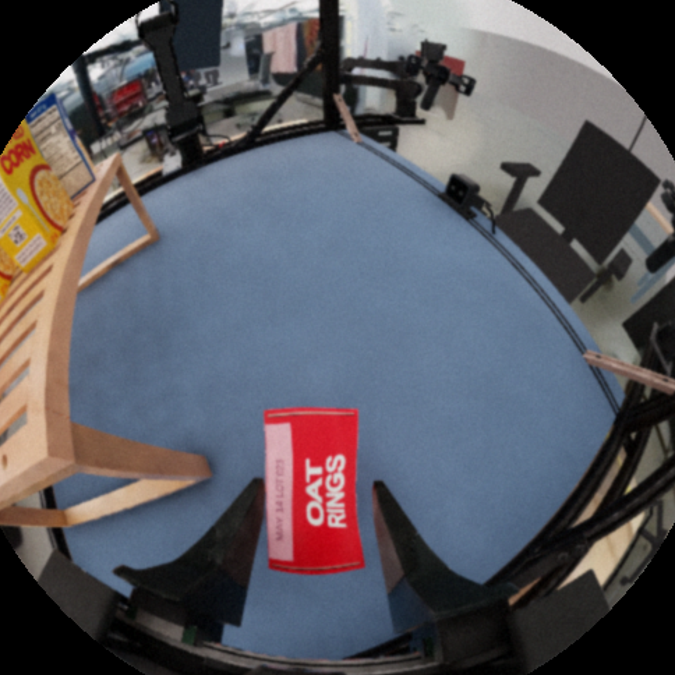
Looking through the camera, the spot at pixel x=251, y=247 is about 33 cm away.
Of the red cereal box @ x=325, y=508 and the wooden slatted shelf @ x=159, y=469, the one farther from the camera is the wooden slatted shelf.
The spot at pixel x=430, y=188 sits 41 cm from the camera.
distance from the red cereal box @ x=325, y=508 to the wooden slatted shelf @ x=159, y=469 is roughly 12 cm
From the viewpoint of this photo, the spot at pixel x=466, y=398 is 23 cm away.
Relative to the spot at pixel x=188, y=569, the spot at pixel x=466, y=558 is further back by 11 cm.
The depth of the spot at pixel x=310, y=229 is 34 cm.
